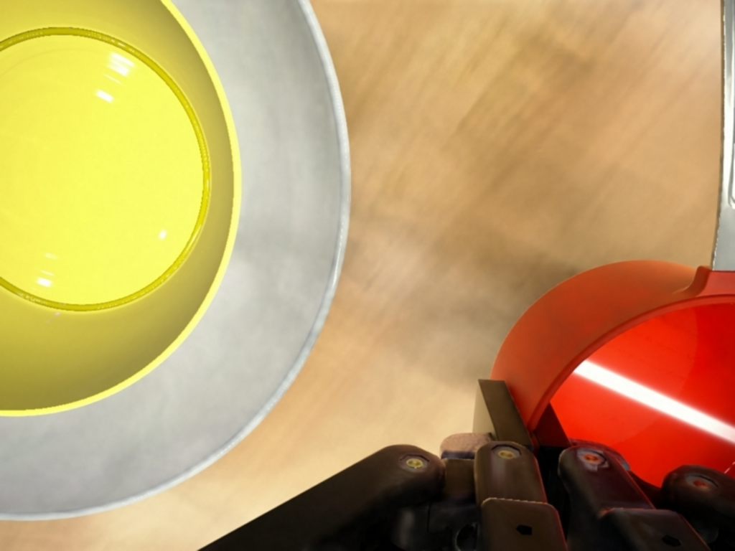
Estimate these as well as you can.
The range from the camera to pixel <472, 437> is 139 mm.
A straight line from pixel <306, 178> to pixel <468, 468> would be 81 mm long.
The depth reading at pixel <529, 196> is 215 mm.
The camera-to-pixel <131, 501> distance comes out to 160 mm.
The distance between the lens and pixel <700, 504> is 109 mm.
